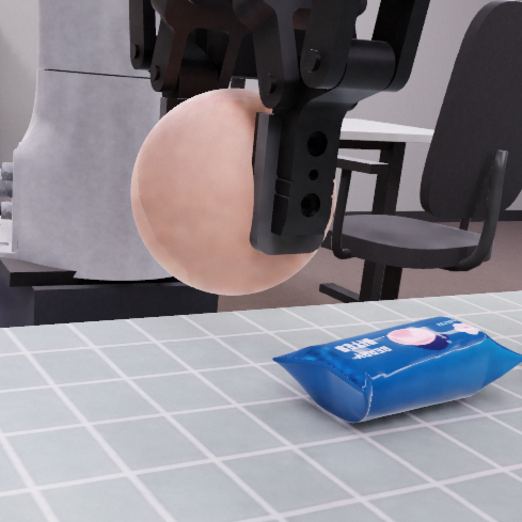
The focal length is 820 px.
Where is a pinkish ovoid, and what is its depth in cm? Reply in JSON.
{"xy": [207, 173], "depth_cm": 22.2}
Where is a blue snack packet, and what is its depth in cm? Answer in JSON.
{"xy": [362, 392], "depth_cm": 35.4}
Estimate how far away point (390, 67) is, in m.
0.19
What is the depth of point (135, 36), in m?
0.28
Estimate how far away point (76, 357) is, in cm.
43.9
